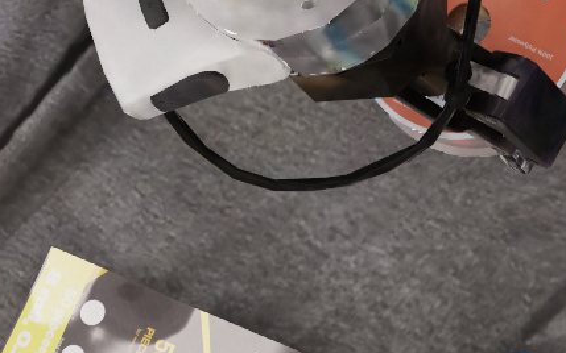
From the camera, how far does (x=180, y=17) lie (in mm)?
1536

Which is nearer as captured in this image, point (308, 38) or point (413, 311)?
point (308, 38)

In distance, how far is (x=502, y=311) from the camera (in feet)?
5.908

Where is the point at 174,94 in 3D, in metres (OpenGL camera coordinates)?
(-0.041, 0.031, -1.545)

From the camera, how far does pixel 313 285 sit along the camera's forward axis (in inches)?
71.98

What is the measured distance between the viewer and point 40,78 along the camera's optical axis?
1871 millimetres

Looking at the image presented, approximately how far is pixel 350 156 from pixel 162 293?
104mm

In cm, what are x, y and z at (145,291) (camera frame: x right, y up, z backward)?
(-6.0, -5.0, -178.6)

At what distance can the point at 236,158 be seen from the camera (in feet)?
6.093

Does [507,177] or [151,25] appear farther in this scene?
[507,177]

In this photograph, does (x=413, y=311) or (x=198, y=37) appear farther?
(x=413, y=311)

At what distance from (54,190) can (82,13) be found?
3.22 inches

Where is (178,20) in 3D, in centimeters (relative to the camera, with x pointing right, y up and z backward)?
(-3.9, 5.8, -153.6)

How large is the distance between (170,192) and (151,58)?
0.324 meters

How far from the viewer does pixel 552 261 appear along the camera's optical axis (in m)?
1.799

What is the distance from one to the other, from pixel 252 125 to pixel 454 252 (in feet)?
0.376

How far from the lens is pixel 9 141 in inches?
73.63

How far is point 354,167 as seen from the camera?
183.8cm

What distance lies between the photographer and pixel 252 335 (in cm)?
176.7

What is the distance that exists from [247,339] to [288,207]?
3.71 inches

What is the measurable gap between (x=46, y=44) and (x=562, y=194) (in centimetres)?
24.9
